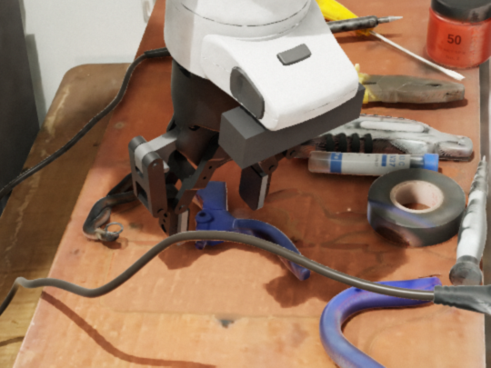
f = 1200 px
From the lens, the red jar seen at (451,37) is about 40.4 inches away.
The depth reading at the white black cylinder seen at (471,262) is 31.9 inches.
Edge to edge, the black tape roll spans 2.8 inches.
